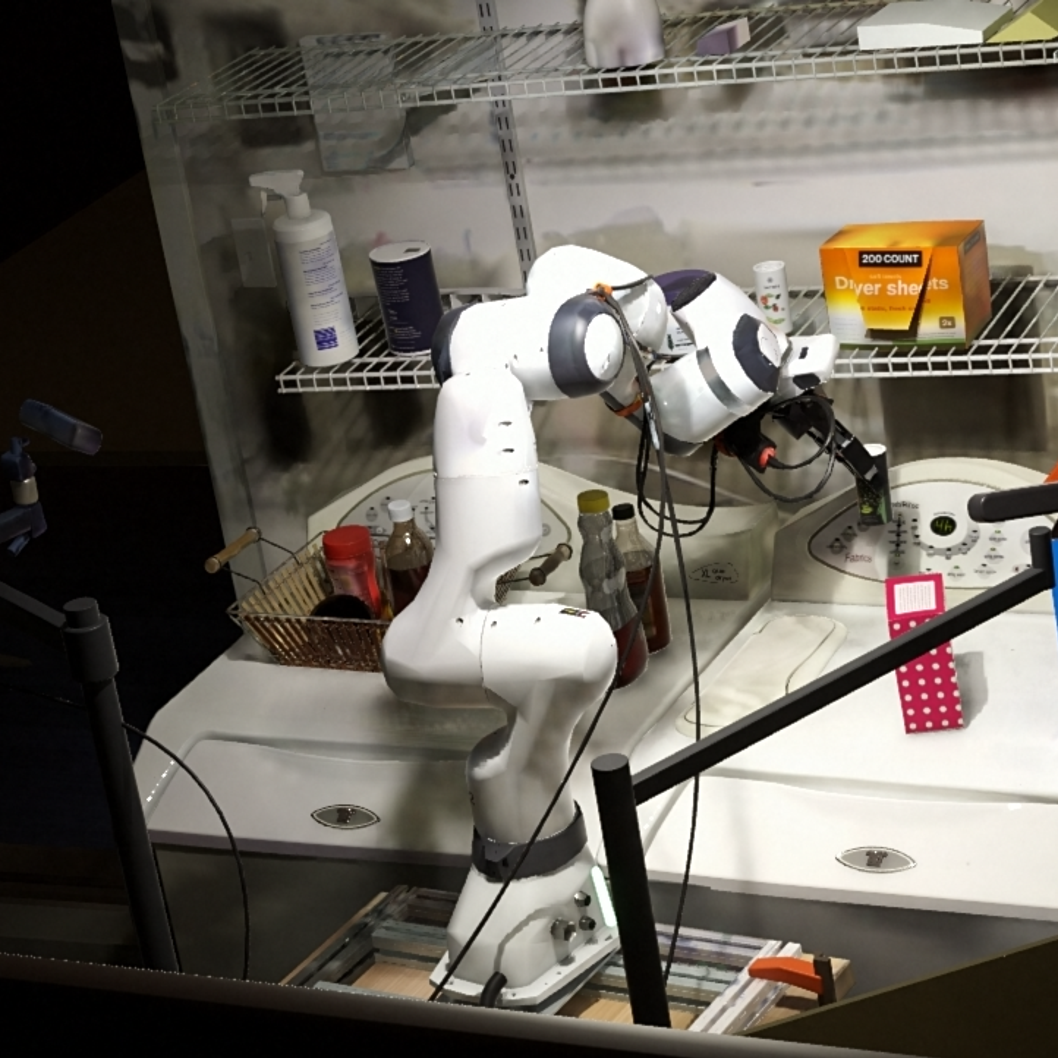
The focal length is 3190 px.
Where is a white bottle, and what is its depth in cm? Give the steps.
Location: (299, 251)
Edges: (280, 170), (337, 364)
Size in pixels = sqrt((337 - 280)^2 + (364 - 170)^2) = 202 px
Actual size: about 27.2 cm
Depth = focal length * actual size / size in pixels = 3190 * 27.2 / 202 = 429.5 cm
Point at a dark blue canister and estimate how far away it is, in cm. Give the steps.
Location: (393, 271)
Edges: (397, 242), (422, 354)
Size in pixels = sqrt((422 - 397)^2 + (354 - 242)^2) = 115 px
Actual size: about 15.6 cm
Depth = focal length * actual size / size in pixels = 3190 * 15.6 / 115 = 432.7 cm
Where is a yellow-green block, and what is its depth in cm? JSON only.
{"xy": [1041, 22], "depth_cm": 369.4}
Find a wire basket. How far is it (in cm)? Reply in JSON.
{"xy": [286, 642], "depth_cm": 413.4}
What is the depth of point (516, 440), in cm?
327.5
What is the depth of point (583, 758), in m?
3.794
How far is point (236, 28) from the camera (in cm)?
449.8
